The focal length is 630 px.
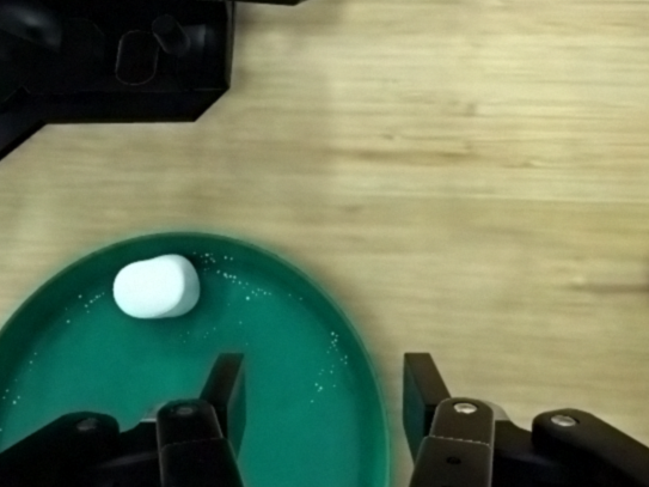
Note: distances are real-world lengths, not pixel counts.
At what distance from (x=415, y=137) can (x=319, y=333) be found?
0.354 feet

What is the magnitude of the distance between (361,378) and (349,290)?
0.138 ft

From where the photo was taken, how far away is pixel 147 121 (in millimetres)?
322

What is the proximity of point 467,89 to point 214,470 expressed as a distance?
0.261 metres

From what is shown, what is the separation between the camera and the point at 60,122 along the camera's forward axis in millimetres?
325

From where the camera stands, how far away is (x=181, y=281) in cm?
27.1

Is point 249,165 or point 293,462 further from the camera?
point 249,165

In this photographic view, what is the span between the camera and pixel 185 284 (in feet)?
0.897

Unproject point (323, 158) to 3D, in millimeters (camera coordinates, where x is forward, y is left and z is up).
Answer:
(313, 1, 43)

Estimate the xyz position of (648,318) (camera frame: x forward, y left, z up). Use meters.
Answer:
(0.284, -0.145, -0.033)

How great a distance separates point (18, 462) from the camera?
0.364ft

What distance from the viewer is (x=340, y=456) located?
274 mm

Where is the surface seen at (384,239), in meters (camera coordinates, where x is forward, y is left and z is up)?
(0.301, -0.028, 0.002)

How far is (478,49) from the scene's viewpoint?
0.322 meters

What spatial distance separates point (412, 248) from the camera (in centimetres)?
29.9

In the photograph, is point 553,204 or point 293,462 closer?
point 293,462

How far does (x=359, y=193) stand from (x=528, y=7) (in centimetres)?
13.5

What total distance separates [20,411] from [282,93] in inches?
7.68

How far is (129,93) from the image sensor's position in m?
0.322

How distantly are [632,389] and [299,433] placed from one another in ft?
0.479
